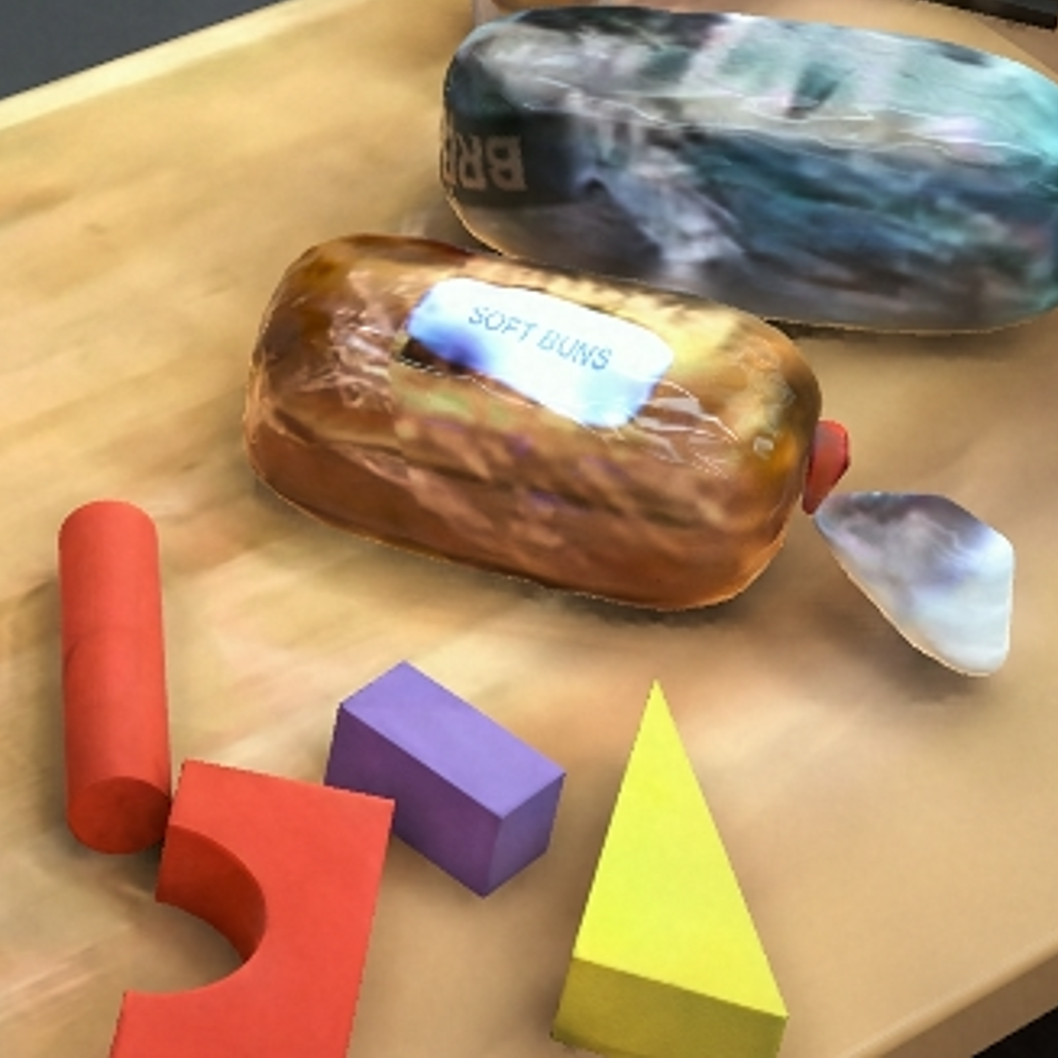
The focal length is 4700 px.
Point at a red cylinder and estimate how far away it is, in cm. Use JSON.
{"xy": [131, 719], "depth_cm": 162.3}
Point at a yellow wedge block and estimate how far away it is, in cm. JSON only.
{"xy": [661, 985], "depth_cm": 155.8}
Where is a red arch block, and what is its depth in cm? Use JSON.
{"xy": [263, 897], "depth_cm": 156.4}
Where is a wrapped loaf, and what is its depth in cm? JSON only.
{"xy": [920, 189], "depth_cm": 186.5}
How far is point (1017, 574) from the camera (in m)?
1.819
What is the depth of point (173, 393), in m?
1.830
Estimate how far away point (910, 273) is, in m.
1.887
